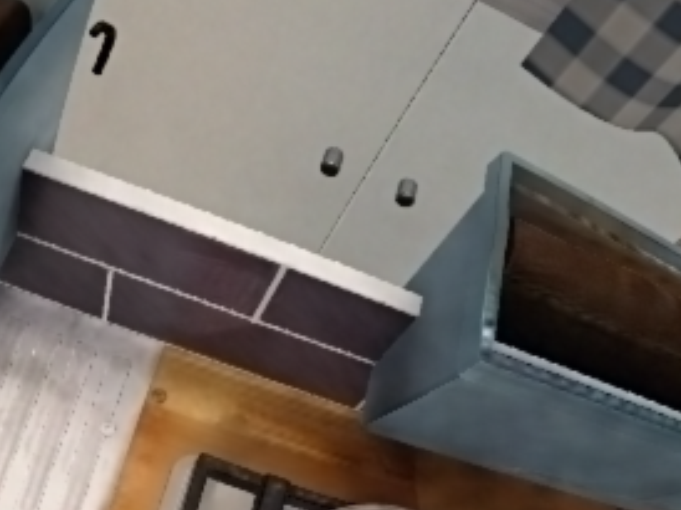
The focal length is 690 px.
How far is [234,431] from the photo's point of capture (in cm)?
31.0

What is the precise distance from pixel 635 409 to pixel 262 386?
0.190 metres

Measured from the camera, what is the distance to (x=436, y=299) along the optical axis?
0.247 meters

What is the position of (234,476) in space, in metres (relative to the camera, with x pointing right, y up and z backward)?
(-0.045, -0.092, -0.274)

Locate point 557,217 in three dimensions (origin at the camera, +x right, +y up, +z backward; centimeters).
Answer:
(7.8, 1.4, -24.0)

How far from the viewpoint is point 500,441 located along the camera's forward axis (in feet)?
0.810

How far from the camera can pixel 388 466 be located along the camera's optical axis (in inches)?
12.87

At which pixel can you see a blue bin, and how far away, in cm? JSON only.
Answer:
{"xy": [461, 401], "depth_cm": 21.4}

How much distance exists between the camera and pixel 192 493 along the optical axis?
0.264m

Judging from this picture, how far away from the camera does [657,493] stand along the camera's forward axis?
0.267 meters

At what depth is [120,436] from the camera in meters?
0.290

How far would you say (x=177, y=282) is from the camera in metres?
0.277
